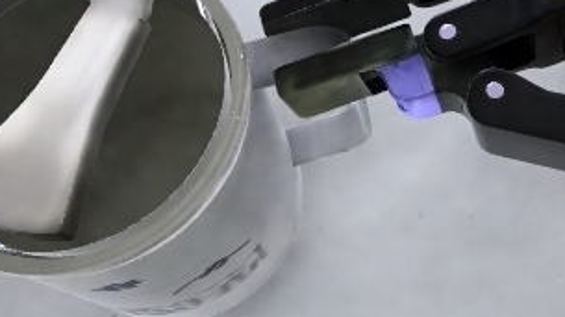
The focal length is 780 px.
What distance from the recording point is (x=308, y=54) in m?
0.204

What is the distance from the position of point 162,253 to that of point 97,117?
3.7 centimetres

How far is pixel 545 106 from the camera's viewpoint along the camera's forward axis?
0.562 ft

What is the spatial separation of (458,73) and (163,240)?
81 millimetres

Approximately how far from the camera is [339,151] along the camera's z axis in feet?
0.854

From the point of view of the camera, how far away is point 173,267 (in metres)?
0.209

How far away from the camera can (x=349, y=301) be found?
30.7 cm

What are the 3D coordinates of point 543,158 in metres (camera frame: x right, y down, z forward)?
(0.064, 0.000, 0.185)

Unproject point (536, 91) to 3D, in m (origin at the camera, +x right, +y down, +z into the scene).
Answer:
(0.058, -0.015, 0.173)

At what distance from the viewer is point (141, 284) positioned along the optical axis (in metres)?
0.212

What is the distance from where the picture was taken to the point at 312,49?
20.5cm

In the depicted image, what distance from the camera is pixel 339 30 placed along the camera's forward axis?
0.692 ft

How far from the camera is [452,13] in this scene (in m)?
0.184

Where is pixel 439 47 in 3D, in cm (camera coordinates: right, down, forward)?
(3.7, -2.6, 18.3)
